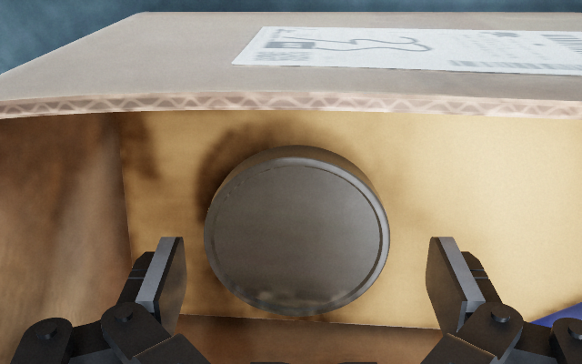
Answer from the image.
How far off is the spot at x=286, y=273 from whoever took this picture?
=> about 21.3 cm
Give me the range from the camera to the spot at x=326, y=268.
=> about 21.2 cm
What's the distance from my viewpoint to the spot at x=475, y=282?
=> about 15.9 cm
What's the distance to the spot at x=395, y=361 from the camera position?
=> about 22.8 cm
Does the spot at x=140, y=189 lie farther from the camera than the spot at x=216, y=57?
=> yep
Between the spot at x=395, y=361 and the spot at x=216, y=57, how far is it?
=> about 15.3 cm
